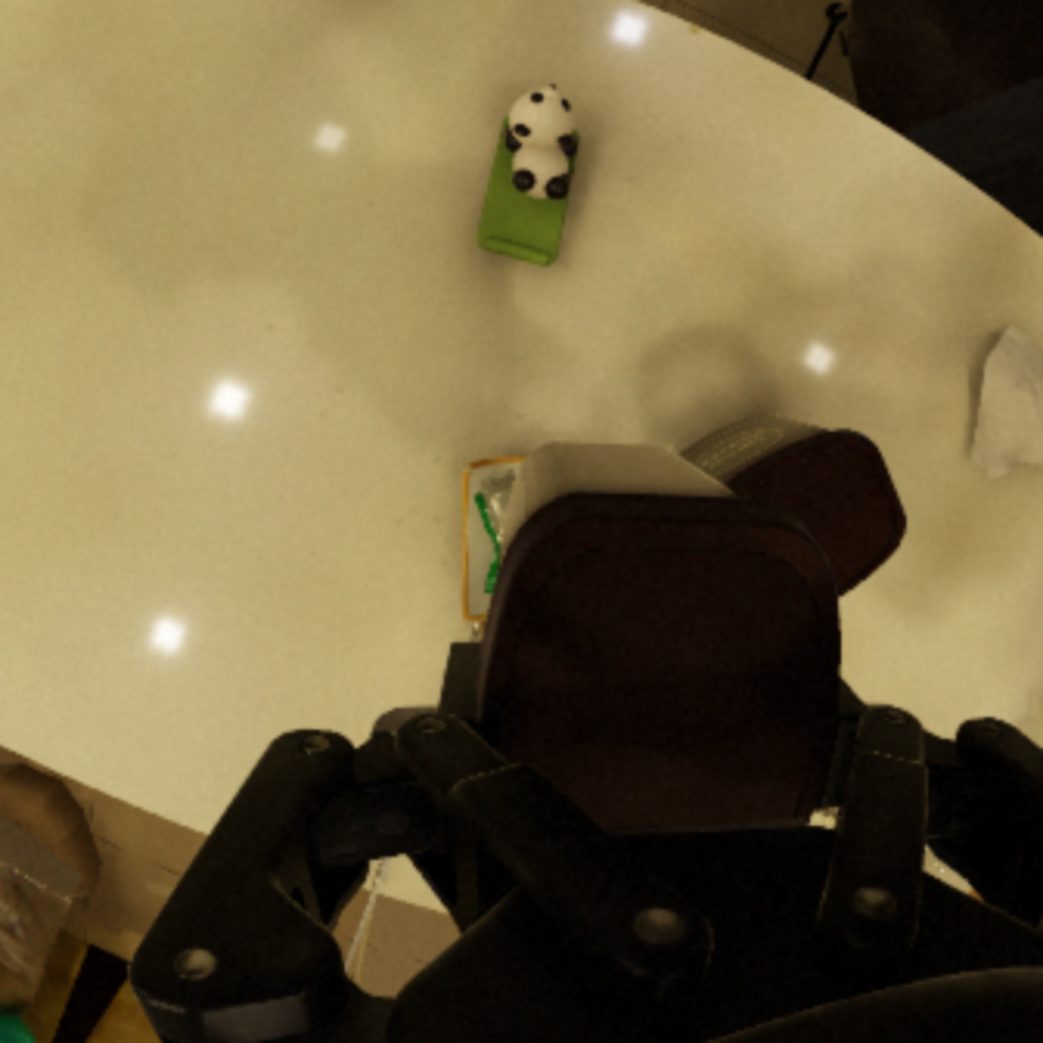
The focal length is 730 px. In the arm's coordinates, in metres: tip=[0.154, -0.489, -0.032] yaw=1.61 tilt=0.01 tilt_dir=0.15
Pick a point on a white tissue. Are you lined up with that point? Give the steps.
White tissue: pixel (1016, 370)
Going straight down, the gripper lands at: (600, 583)
Gap right in the image ~ 0.269 m
Gap up in the image ~ 0.089 m
Image right, in the arm's axes = (cos(yaw), sin(yaw)) = (cos(1.61), sin(1.61)) = (-0.039, 0.999)
Image up, in the arm's axes = (-sin(yaw), cos(yaw)) = (-0.999, -0.039)
Move = gap right * image right + gap up * image up = 0.269 * (-0.039, 0.999) + 0.089 * (-0.999, -0.039) = (-0.099, 0.265) m
Target = tip + move = (0.154, -0.489) + (-0.099, 0.265) = (0.055, -0.224) m
Length of the move = sqrt((-0.099)**2 + 0.265**2) = 0.283 m
Lined up (within 0.02 m)? 0.283 >= 0.02, so no
